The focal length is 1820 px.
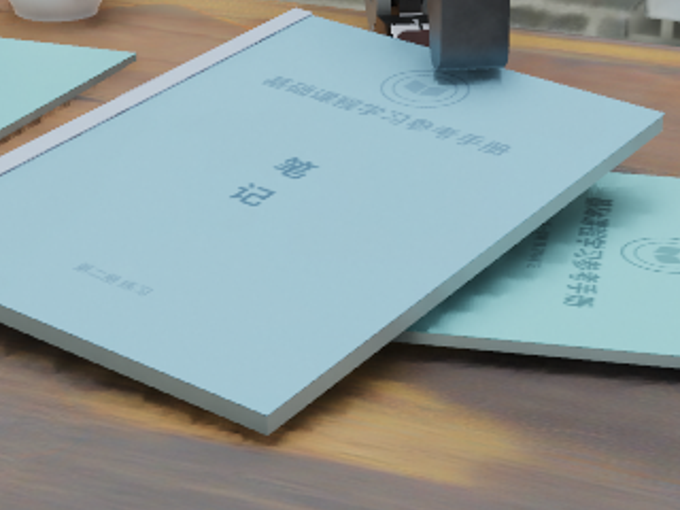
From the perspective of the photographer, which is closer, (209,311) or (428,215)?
(209,311)

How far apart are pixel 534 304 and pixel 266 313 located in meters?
0.113

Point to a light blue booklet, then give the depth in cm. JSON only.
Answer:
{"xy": [296, 137], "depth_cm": 80.2}

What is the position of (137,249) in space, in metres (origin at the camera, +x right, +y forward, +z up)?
(-0.079, 0.716, 0.002)

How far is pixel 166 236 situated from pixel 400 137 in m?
0.130

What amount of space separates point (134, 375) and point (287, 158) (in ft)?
0.541

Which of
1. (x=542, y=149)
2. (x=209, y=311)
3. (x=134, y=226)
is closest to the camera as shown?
(x=209, y=311)

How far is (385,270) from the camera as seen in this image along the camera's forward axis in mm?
700

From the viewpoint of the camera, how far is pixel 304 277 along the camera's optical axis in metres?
0.697

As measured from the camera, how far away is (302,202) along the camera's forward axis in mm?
749

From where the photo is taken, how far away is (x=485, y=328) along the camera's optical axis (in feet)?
2.282

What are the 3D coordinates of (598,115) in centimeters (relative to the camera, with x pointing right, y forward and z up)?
(11.7, 81.9, 6.3)

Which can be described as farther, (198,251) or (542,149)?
(542,149)

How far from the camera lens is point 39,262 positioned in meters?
0.708

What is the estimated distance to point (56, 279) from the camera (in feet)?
2.287

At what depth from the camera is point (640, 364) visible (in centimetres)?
67.9

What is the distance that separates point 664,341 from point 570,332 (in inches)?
1.40

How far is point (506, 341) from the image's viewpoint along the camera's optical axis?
68.7cm
